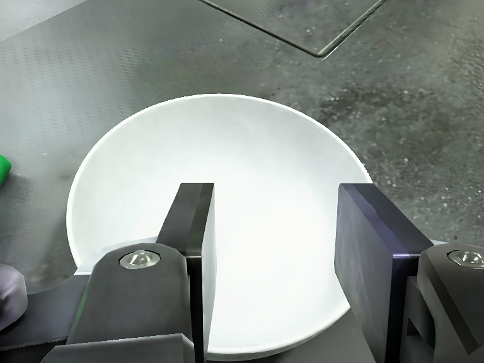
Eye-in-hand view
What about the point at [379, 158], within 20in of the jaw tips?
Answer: Yes.
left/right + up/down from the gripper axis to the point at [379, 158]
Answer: 4.1in right, 1.8in down.
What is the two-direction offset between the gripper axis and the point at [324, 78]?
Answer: 2.8in right, 0.5in up.
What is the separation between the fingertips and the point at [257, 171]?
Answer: 8.8in.
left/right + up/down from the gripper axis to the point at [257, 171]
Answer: 0.1in right, 1.8in down.
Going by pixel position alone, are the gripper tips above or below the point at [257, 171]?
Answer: Below.
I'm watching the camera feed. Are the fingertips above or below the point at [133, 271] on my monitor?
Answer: Above.
